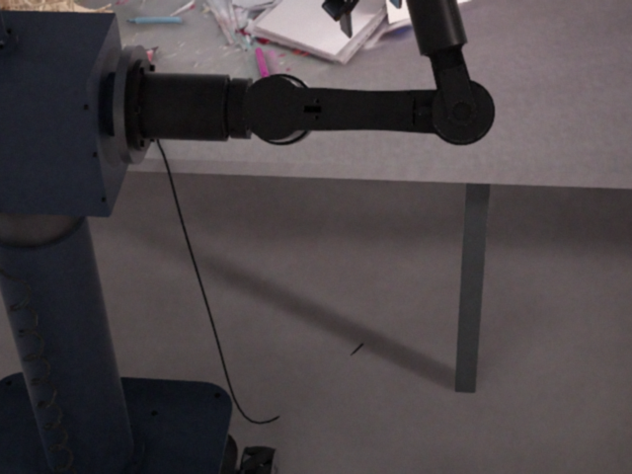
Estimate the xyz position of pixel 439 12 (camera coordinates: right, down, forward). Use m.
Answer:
(0.164, -0.297, 1.672)

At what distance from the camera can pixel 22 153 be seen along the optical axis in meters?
1.730

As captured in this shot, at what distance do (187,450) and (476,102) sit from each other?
1018 millimetres

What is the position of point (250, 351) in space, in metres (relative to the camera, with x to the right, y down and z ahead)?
(-0.149, 0.259, 2.873)

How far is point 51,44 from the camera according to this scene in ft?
5.634

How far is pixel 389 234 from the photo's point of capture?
124.29 inches

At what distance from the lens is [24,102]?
167.1cm

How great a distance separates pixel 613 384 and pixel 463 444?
37.5 centimetres

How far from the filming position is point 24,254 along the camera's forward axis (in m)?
1.875

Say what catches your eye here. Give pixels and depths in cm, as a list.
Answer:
- white rectangular slab (343, 56): 239.8 cm

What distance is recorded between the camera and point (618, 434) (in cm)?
265.3

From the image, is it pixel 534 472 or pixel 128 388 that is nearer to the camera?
pixel 128 388

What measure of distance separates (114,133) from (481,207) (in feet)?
2.908

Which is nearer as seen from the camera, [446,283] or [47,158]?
[47,158]

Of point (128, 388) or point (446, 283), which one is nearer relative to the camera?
point (128, 388)

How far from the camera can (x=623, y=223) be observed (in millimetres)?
3156

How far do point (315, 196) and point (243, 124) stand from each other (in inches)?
61.70

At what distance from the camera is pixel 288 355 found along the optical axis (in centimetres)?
285.7
